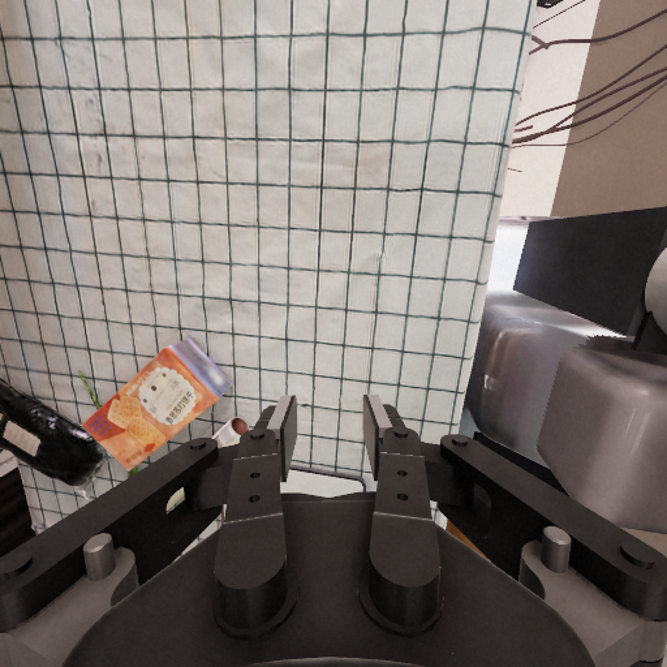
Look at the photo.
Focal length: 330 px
Operator: Fingertips: closer than 53 centimeters to the spot at pixel x=485, y=237?
Robot: yes
Operator: In order to align with the spot at pixel x=658, y=300, should the arm translate left or right? Reply in plain English.
Robot: Pretty sure it's right.
Operator: Measure how far the spot at pixel x=332, y=370 is from the gripper's fingertips. [centimeters] Reply in plain English.
Robot: Something like 28.6 centimeters.
Operator: Please report the distance between the lens and the spot at pixel x=658, y=300. [centimeters] Reply in plain English.
Robot: The depth is 34.5 centimeters.
Operator: How far do you have to raise or lower the gripper, in its own frame, to point straight at the spot at pixel x=658, y=300 in centimeters? Reply in plain English.
Robot: It's 3.9 centimeters up.
